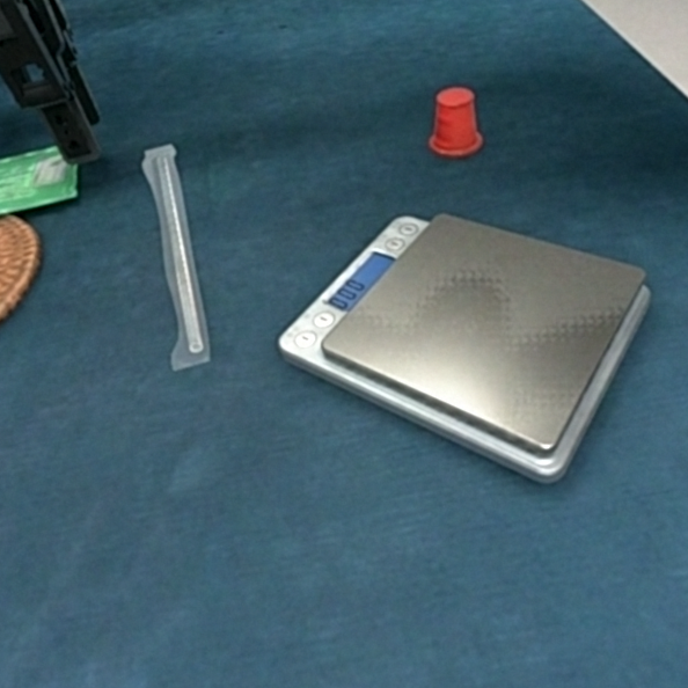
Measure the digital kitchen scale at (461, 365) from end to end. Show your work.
True size ≈ 12.5 cm
Edges: (353, 261), (609, 384)
Apparent size = sqrt((609 - 353)^2 + (384 - 261)^2) = 284 px
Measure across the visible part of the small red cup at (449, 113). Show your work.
True size ≈ 3.8 cm
Edges: (445, 90), (458, 156)
Apparent size = sqrt((458 - 445)^2 + (156 - 90)^2) = 67 px
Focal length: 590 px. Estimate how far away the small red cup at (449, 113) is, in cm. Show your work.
Distance = focal length * true size / apparent size = 590 * 3.8 / 67 = 33.5 cm
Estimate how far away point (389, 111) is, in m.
0.400
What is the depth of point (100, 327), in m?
0.286
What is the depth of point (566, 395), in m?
0.201
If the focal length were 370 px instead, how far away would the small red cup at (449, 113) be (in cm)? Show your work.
Distance = focal length * true size / apparent size = 370 * 3.8 / 67 = 21.0 cm
